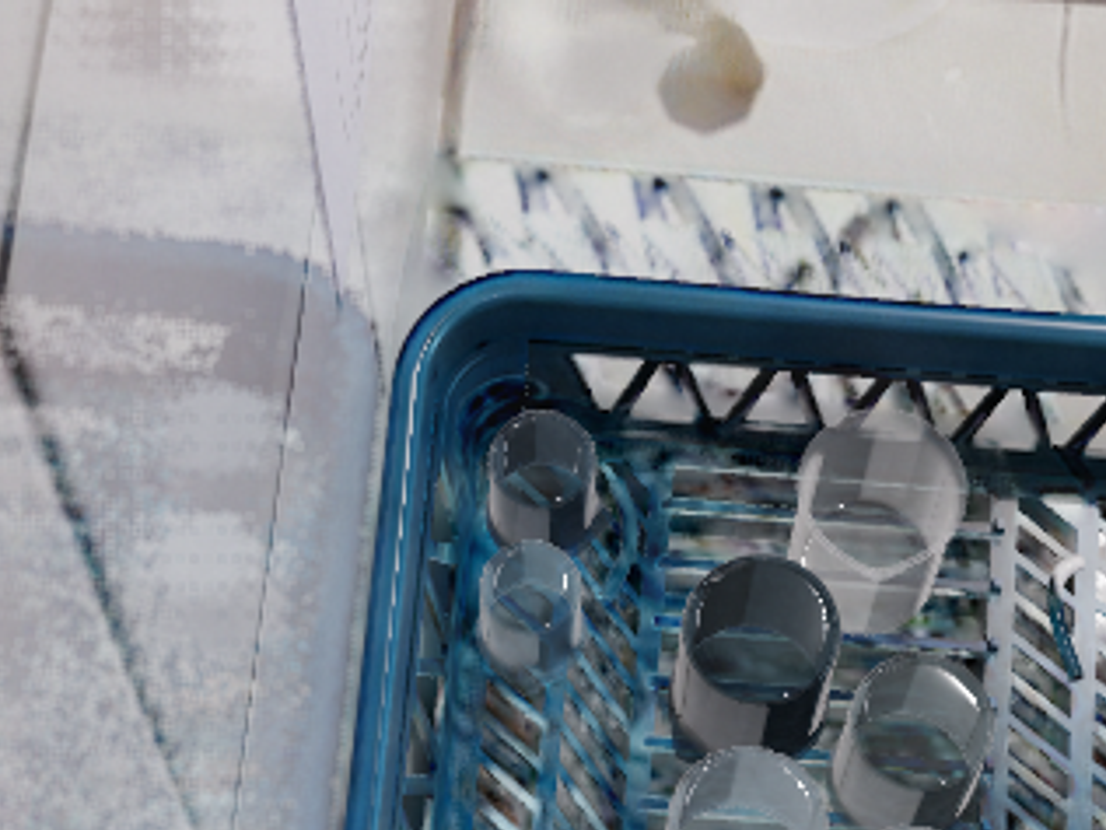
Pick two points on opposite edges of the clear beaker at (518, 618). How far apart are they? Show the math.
Physical size ≈ 3.1 cm
Opposite edges: (480, 618), (584, 618)
Apparent size = 584 - 480 = 104 px
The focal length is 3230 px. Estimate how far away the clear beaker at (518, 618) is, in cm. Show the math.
Depth = focal length * physical size / apparent size = 3230 * 3.1 / 104 = 96.3 cm
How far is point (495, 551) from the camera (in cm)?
100.2
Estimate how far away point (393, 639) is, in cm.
91.5
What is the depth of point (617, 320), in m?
0.96
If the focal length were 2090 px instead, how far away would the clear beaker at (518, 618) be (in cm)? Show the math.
Depth = focal length * physical size / apparent size = 2090 * 3.1 / 104 = 62.3 cm
